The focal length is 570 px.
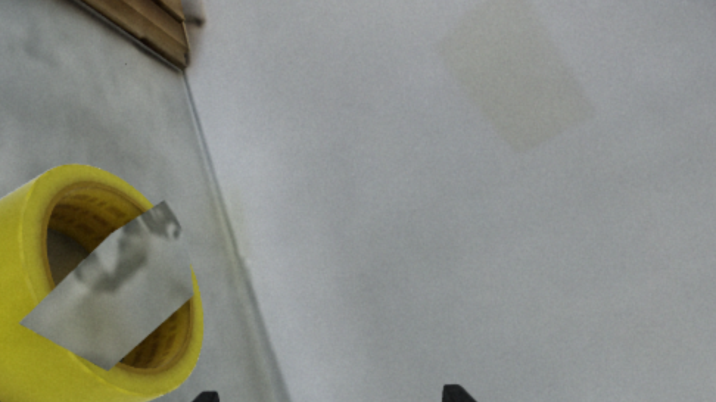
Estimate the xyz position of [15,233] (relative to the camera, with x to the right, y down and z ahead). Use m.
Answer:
(-0.110, 0.010, 0.179)

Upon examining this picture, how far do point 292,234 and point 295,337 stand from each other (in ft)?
0.217

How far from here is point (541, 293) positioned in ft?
0.986

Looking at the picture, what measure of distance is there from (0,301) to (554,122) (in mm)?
271

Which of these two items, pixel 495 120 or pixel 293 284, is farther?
pixel 293 284

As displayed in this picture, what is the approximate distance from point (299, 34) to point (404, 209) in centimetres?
15.4

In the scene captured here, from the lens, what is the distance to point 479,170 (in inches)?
12.95

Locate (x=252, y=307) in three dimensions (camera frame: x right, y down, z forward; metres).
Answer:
(-0.070, 0.070, 0.375)

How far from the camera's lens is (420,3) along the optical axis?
1.215 feet

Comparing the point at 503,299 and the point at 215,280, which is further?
the point at 215,280

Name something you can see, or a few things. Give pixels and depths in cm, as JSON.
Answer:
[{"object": "tape scrap", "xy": [84, 324], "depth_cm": 18.5}]

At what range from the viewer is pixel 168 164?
36.6cm

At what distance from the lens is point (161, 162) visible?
35.8 centimetres

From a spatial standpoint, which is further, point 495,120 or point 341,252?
point 341,252

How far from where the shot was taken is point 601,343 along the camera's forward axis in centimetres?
28.4

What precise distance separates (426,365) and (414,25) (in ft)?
0.682

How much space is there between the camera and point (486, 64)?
342 mm

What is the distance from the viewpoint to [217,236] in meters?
0.383
